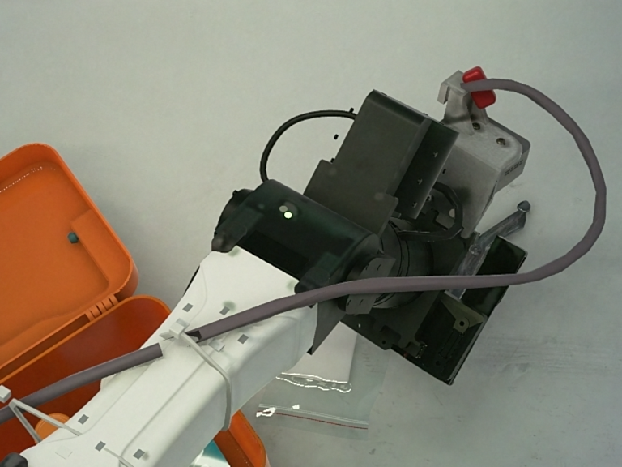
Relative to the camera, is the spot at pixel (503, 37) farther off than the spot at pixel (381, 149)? yes
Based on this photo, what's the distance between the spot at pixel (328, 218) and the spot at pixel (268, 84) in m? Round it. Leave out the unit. 0.4
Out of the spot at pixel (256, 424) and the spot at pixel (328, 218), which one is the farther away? spot at pixel (256, 424)
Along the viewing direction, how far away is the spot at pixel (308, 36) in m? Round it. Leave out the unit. 1.3
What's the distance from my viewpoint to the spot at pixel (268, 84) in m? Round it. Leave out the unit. 1.3
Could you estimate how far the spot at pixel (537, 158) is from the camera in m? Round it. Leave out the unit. 1.2
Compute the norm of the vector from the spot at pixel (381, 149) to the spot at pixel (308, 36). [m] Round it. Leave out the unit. 0.4
